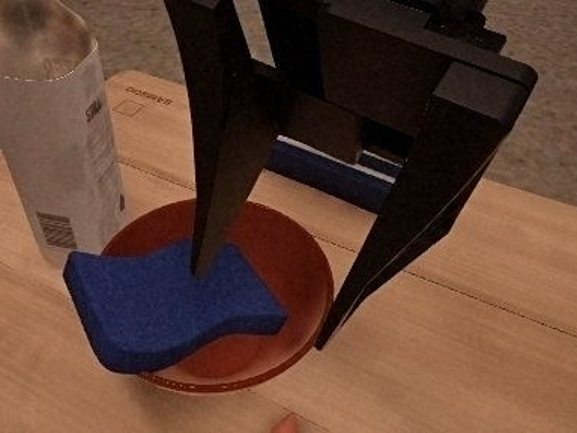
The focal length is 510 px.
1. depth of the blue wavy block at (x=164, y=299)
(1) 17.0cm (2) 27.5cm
2
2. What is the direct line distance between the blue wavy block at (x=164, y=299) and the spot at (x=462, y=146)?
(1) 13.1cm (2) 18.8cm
2
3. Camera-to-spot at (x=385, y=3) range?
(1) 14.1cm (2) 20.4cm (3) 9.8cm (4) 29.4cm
1
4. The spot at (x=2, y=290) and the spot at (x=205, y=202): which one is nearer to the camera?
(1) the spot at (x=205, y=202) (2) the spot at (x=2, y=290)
1
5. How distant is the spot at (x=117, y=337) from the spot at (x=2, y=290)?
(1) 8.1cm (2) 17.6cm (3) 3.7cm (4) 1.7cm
2
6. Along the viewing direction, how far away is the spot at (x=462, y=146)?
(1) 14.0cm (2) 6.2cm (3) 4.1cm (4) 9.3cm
1
